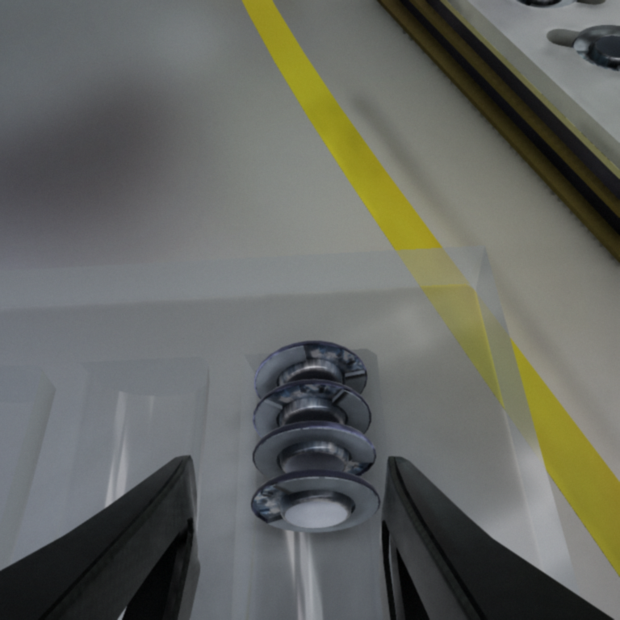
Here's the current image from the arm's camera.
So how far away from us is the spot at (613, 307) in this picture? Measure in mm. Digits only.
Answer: 172
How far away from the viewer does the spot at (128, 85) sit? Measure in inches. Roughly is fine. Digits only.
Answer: 10
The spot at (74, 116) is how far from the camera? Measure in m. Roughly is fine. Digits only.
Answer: 0.24
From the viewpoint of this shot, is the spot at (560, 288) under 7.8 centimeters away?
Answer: no
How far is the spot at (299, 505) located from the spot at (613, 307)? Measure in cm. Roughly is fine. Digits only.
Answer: 13
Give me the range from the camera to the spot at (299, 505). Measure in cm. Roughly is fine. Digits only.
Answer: 12
